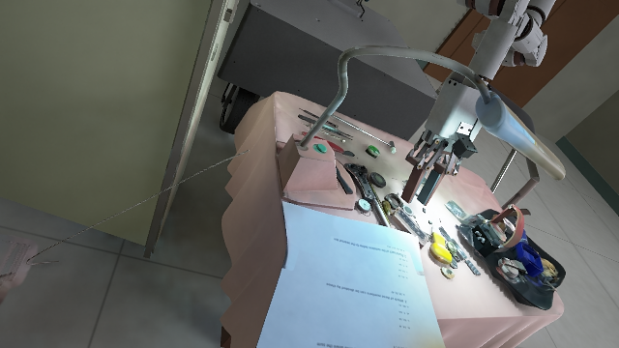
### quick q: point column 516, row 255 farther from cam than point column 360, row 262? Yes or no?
yes

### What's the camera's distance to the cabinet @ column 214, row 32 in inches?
20.8

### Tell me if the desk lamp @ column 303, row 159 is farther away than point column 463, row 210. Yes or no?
no

